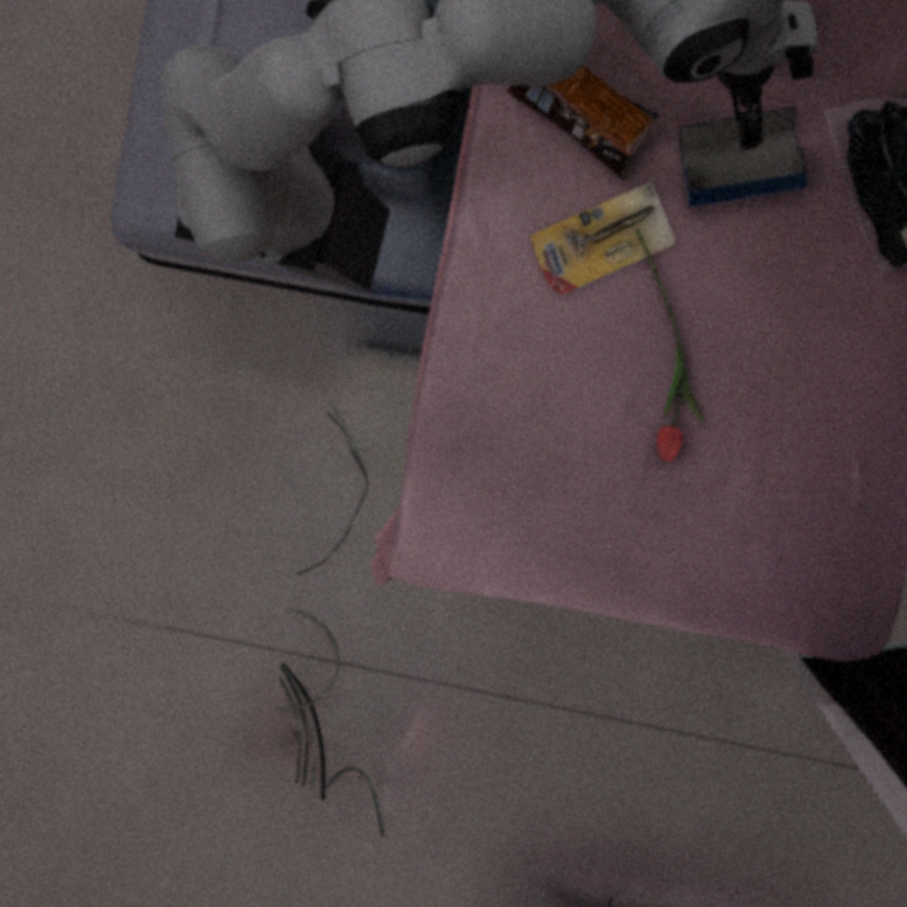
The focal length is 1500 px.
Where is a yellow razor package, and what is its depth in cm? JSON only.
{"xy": [584, 243], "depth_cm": 210.2}
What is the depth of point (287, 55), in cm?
153.7
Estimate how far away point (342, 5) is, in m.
1.528
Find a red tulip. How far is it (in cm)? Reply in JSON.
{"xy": [663, 441], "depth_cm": 209.8}
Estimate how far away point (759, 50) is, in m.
1.807
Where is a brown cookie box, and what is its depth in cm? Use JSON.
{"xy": [601, 98], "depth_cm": 201.9}
